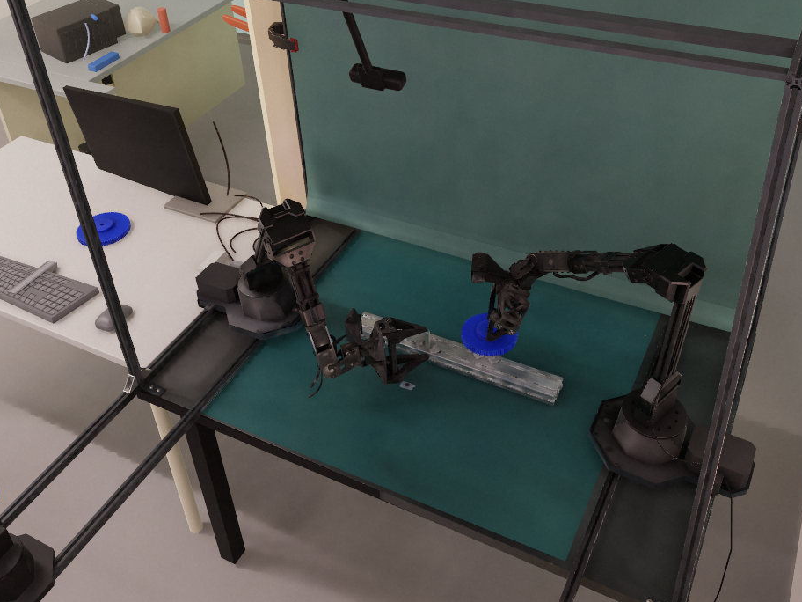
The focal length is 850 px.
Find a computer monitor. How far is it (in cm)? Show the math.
Location: (148, 151)
Edges: (66, 95), (241, 200)
Apparent size = √((241 − 66)² + (200 − 95)²) = 204 px
Real size ≈ 60.9 cm
Distance = focal length × real size ÷ apparent size = 850 × 60.9 ÷ 204 = 253.8 cm
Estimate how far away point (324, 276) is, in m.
2.231
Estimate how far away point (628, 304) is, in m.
2.040
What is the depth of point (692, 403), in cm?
181.1
